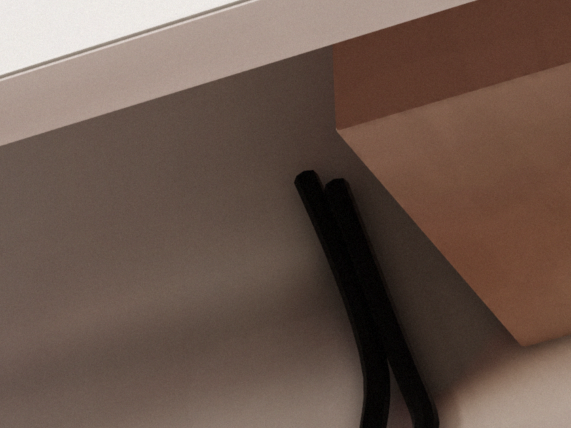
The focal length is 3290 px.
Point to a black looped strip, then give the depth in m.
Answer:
(360,277), 0.847 m

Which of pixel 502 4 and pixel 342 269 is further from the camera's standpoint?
pixel 342 269

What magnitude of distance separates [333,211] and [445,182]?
0.109 metres

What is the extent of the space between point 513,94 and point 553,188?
0.132 feet

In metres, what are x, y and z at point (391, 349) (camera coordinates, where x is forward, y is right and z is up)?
(0.831, 0.027, -0.034)

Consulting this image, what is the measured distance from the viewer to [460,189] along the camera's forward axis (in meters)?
0.759

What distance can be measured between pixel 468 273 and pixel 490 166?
4.6 centimetres

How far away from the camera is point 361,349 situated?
83.6cm

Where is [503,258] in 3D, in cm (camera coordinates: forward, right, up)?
(78.5, 5.2, -1.1)

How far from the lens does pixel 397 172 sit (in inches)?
29.63

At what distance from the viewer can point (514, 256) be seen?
30.89 inches

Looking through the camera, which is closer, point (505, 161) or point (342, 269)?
point (505, 161)

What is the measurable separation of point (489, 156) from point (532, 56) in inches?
1.33

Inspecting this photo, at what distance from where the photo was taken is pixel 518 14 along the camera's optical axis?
73.1 cm

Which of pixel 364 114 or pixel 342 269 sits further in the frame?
pixel 342 269

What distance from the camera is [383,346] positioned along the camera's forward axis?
0.835 m

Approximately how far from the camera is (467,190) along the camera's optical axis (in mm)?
760

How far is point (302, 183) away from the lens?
2.855 ft
